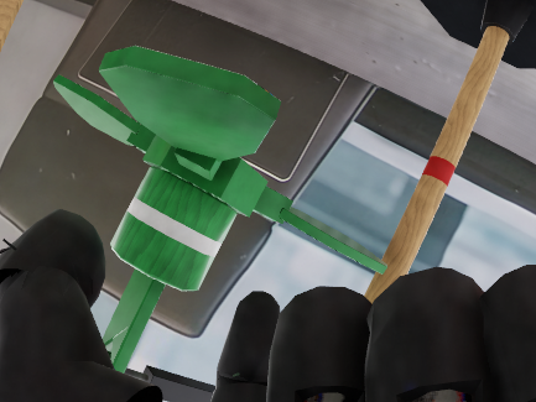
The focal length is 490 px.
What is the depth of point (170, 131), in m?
0.126
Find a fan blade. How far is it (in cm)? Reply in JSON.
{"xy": [183, 114], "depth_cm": 10.6}
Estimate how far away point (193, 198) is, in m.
0.166
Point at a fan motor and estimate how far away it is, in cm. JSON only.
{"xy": [164, 224], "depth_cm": 16.4}
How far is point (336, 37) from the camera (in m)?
0.489
